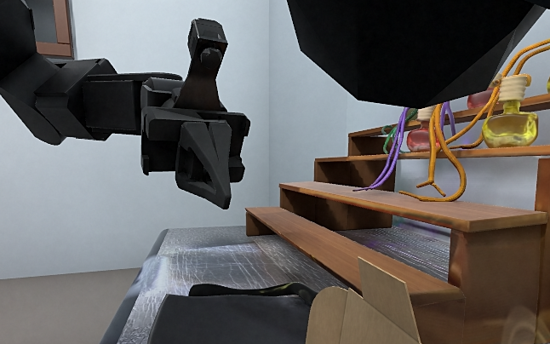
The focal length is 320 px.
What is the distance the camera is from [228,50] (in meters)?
1.69

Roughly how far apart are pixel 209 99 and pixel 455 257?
9.82 inches

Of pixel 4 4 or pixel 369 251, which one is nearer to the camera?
pixel 369 251

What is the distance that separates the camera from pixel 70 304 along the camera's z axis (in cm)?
111.4

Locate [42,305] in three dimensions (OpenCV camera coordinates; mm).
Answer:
(-883, 514, 1103)

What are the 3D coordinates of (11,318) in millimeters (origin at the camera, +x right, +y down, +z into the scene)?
(-915, 516, 994)

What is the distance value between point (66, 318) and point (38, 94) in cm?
90.4

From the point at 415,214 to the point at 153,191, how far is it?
58.62 inches

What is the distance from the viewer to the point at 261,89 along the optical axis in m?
1.74

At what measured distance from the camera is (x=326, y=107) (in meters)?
1.12

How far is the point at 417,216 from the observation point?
28.0 cm

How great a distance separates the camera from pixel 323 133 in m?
1.14

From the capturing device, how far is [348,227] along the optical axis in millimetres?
706

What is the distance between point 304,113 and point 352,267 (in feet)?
3.51

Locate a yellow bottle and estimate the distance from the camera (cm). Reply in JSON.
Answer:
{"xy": [518, 123], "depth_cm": 31.3}

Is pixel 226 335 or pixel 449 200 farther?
pixel 449 200

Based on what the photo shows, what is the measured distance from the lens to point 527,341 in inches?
9.78

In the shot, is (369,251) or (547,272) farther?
(369,251)

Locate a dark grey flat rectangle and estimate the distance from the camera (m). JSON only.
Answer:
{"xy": [201, 337], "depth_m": 0.240}
